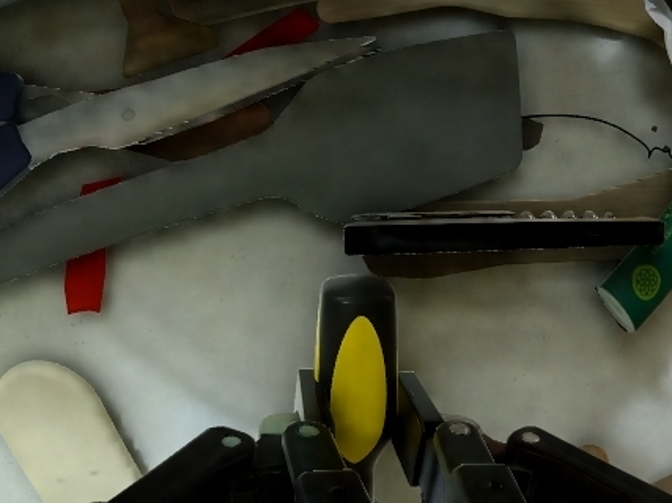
How far does the grey spatula at pixel (430, 99) lie from the point of view of this shot? Answer in a sentence. I'd say 0.165 metres.
How far does the spot at pixel (660, 349) lie from the point of view of this shot? Answer in a sentence. I'd say 0.211 metres.
How far does the spot at pixel (644, 426) lie from the point of view of this shot? Answer in a sentence. I'd say 0.220 metres.
How far does the spot at pixel (537, 35) lie from the point of view of this shot? Answer in a sentence. I'd say 0.172 metres.
